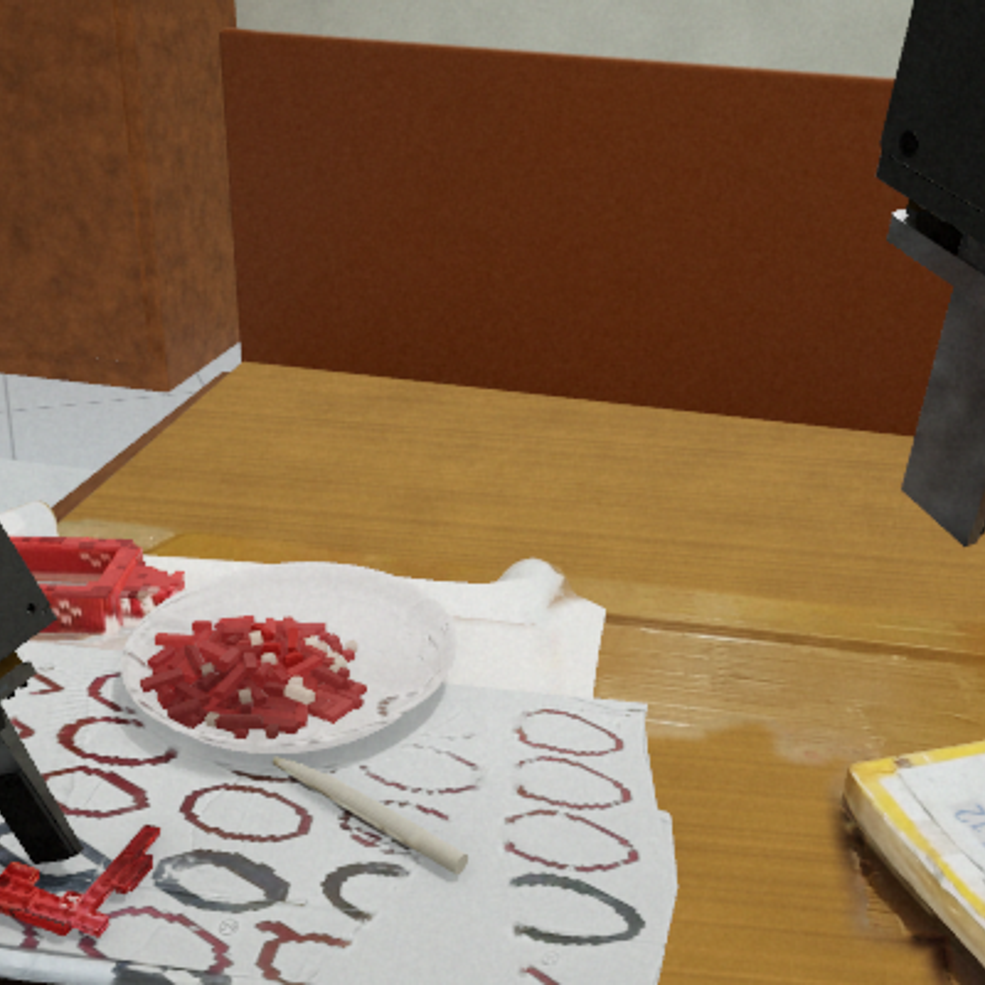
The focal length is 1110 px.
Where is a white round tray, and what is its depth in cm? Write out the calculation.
Location: (397, 675)
Endpoints: (123, 657), (455, 657)
Apparent span = 455 - 123 = 332 px
Real span ≈ 17.9 cm
Distance = focal length × real span / apparent span = 1110 × 17.9 / 332 = 59.8 cm
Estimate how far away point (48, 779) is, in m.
0.529
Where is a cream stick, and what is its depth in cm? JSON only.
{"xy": [385, 823], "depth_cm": 50.4}
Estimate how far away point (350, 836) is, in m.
0.507
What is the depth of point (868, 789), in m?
0.869
